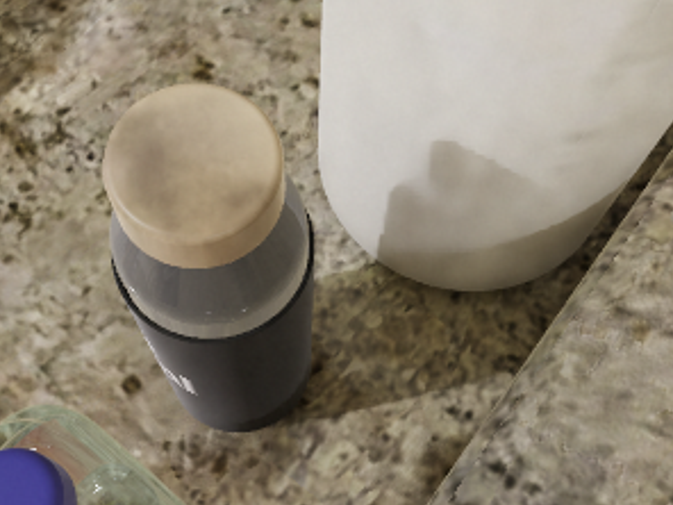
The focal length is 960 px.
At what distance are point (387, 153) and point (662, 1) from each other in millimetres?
148

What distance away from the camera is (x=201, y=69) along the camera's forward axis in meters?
0.54

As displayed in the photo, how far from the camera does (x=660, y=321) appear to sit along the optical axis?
0.37 m

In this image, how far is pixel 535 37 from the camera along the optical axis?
282 mm

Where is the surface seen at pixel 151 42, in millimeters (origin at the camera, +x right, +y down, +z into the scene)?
(-105, -120, 544)

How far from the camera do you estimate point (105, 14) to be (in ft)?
1.80

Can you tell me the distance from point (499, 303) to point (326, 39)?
0.18 meters

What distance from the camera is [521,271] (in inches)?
18.62

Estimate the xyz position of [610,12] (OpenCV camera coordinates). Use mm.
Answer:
(77, -67, 266)

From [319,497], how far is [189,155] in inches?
9.48

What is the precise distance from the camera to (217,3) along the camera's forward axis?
55.5cm

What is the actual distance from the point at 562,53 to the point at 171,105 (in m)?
0.12

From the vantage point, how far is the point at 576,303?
380mm

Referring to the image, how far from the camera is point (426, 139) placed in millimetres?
361

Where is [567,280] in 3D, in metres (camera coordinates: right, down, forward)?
(0.121, 0.015, 0.500)

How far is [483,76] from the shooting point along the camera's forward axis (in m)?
0.31
